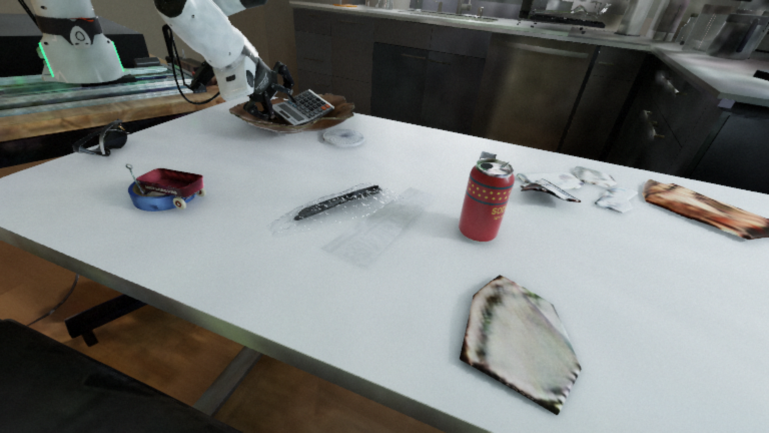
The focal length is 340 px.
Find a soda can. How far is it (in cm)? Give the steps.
Location: (481, 194)
Endpoints: (476, 241), (496, 159)
Size in the image = √((496 - 476)² + (241 - 159)²) = 84 px
Actual size ≈ 13.1 cm
Distance from the camera = focal length · actual size / size in the image = 340 · 13.1 / 84 = 53.0 cm
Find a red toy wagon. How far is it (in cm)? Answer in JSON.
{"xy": [161, 179], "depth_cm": 58.4}
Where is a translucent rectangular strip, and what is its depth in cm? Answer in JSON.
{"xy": [400, 214], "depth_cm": 58.9}
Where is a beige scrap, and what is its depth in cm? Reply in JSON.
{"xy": [519, 341], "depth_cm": 38.3}
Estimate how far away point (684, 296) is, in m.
0.48
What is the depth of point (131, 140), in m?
0.76
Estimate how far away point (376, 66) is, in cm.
262.3
